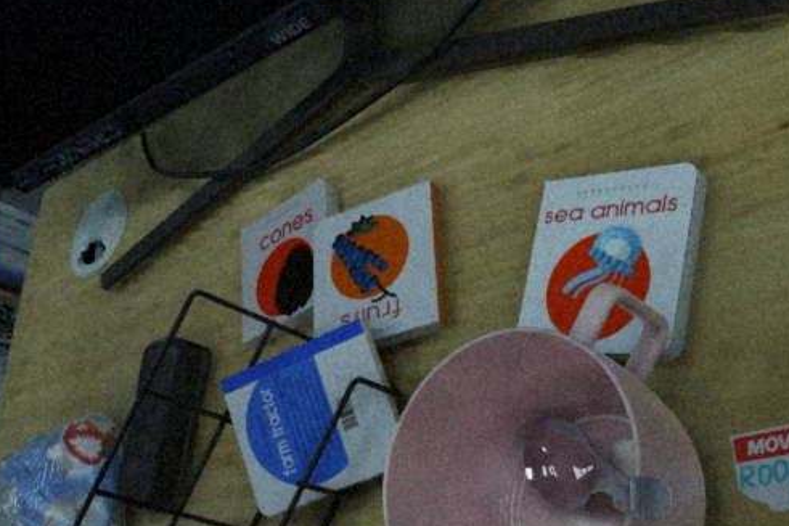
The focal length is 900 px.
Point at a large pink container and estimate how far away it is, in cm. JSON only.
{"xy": [445, 521], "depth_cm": 43.2}
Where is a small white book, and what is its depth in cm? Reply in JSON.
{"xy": [378, 253], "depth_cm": 56.7}
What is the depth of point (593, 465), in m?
0.414
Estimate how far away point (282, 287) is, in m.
0.631
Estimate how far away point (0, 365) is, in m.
1.045
